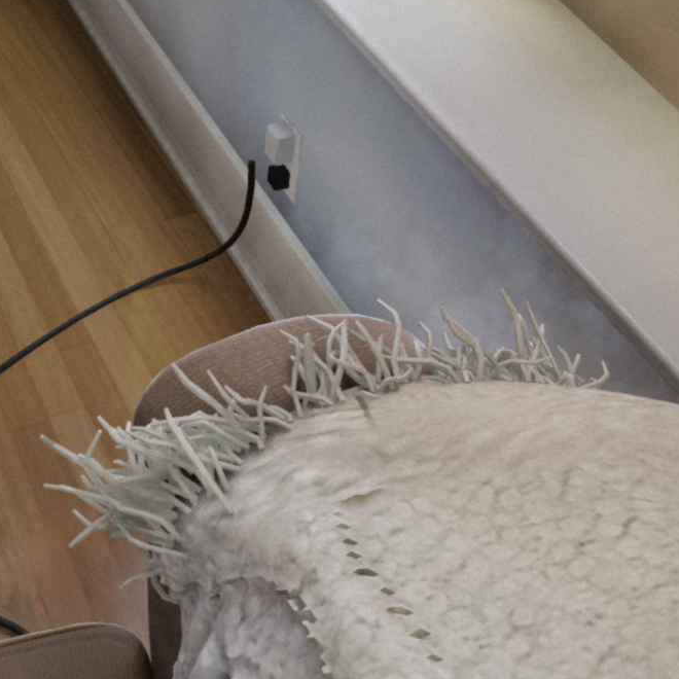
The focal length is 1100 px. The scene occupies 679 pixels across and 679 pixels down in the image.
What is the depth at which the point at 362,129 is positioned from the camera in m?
1.410

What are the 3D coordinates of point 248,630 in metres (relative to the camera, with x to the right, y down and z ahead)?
(-0.049, 0.157, 0.595)

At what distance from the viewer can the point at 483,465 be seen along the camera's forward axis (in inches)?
23.77

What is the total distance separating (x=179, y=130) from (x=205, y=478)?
5.048 ft

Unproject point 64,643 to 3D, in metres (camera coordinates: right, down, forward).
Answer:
(-0.207, 0.229, 0.821)

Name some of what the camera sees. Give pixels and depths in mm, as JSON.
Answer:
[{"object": "fringed blanket", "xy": [484, 533], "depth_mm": 579}]

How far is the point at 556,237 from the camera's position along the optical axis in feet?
3.415

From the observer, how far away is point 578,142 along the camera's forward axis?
1.170 meters

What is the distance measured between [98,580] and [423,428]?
0.892 metres

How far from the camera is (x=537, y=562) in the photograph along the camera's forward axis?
563 millimetres

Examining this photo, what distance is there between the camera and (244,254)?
6.201 ft

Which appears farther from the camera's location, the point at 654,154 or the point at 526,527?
the point at 654,154

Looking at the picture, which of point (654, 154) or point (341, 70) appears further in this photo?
point (341, 70)

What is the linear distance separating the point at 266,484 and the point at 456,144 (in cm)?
63.9

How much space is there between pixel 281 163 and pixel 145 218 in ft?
1.463

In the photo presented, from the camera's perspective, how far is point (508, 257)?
3.854 feet

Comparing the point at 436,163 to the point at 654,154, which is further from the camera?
the point at 436,163

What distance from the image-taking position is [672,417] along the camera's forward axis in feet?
2.077
